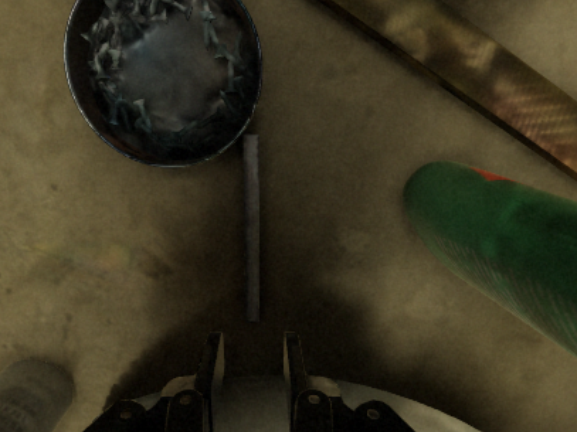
### Is the closest approach of the TCP's axis to the spot at pixel (128, 247) within 4 cm?
A) Yes
B) No
B)

### Which way, and how far, should the hand shift sideways to be centered on the flat brown stick at (492, 89)?
A) 12.0 cm to the right
B) 12.0 cm to the left
A)

### Determine whether the gripper is lined up with the thin stick at (254, 317) to a tolerance of 2.7 cm.
A) No
B) Yes
B)

